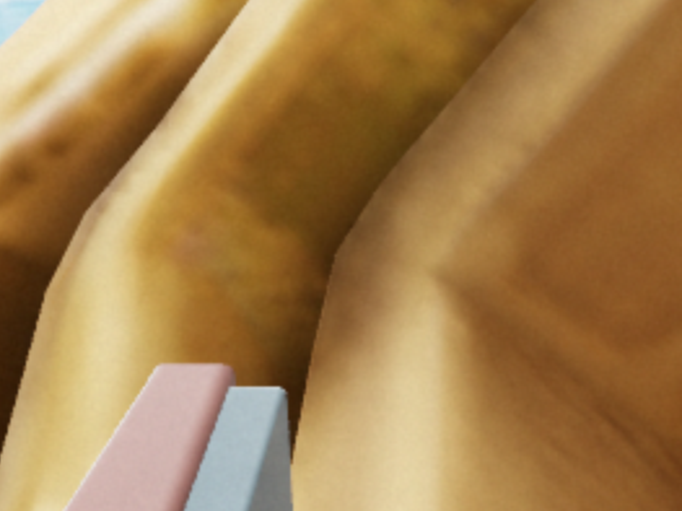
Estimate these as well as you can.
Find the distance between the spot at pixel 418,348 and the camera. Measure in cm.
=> By my estimate, the spot at pixel 418,348 is 11.7 cm from the camera.
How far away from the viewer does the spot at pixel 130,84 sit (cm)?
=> The z-distance from the camera to the spot at pixel 130,84 is 12.3 cm.
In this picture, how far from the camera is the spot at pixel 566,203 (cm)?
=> The spot at pixel 566,203 is at a depth of 12.0 cm.
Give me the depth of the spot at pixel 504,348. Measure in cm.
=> Looking through the camera, the spot at pixel 504,348 is about 12.4 cm away.
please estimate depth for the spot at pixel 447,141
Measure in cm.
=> Relative to the camera, the spot at pixel 447,141 sits at a depth of 12.2 cm.
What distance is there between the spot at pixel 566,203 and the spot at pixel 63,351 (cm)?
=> Between the spot at pixel 566,203 and the spot at pixel 63,351, the distance is 3.6 cm.
